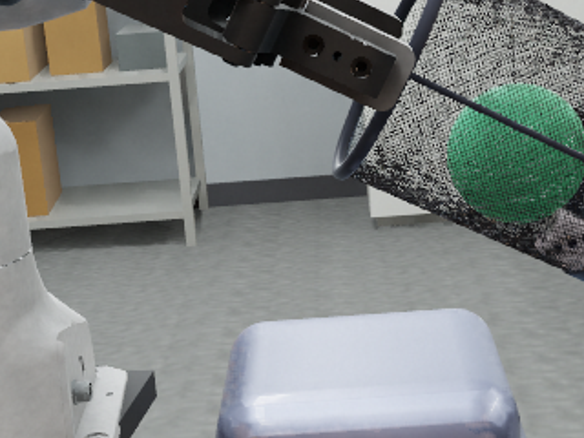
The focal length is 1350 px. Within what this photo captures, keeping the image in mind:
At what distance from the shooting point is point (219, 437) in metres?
0.916

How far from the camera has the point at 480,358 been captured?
96.0 centimetres

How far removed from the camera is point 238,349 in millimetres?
1036

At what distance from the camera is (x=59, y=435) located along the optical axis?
0.858m

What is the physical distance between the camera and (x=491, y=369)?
0.945 meters

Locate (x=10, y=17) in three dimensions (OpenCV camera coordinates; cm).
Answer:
(-16.6, -11.8, 80.5)

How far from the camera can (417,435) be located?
0.896 meters

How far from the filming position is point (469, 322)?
1.037 metres

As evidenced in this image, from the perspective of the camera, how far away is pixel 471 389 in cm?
90.7

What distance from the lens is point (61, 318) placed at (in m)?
0.900
